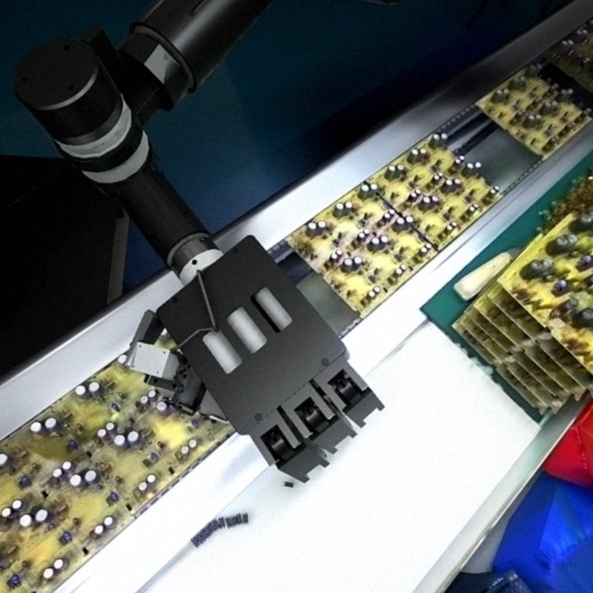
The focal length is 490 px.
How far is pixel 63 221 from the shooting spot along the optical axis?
3.516 feet

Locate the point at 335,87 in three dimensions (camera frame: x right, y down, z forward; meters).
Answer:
(0.153, -0.824, 1.942)

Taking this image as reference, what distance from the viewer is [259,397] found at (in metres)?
0.381

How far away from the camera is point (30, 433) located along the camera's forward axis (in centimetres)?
49.8

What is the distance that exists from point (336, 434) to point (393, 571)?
0.638ft

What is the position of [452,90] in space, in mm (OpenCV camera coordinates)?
(256, -336, 805)

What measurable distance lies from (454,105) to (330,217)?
0.315m

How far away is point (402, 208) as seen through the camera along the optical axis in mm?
689

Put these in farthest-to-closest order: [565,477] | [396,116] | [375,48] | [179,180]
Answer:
[375,48], [179,180], [396,116], [565,477]

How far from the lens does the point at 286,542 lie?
0.488 meters

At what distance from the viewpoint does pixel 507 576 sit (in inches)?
19.98

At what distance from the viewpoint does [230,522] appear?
48.2cm

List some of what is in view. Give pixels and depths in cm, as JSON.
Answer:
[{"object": "green mat", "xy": [438, 313], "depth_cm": 62.5}, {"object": "yellow circuit board", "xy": [391, 252], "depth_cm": 65.5}, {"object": "conveyor track", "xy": [410, 132], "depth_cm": 75.1}]

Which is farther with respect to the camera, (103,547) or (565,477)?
(565,477)

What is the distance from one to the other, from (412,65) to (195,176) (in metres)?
1.080

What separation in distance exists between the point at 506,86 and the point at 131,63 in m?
0.655

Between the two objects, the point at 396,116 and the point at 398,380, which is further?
the point at 396,116

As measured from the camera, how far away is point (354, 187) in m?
0.691
